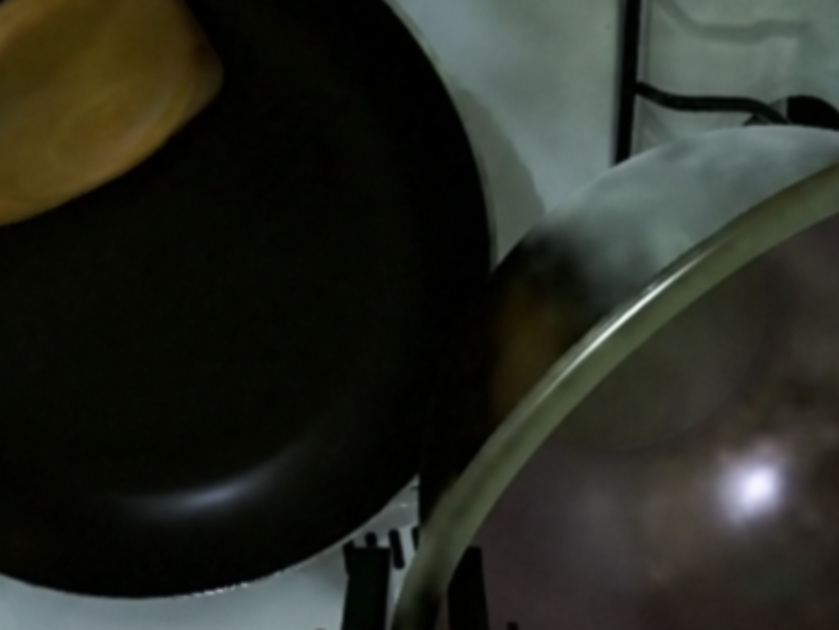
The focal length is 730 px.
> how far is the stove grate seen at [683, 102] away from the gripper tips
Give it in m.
0.208m.
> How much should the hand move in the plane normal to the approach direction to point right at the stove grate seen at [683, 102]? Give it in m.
Right 0.098m / up 0.050m.
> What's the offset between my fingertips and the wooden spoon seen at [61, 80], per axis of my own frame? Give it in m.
Left 0.114m / up 0.073m / forward 0.120m.
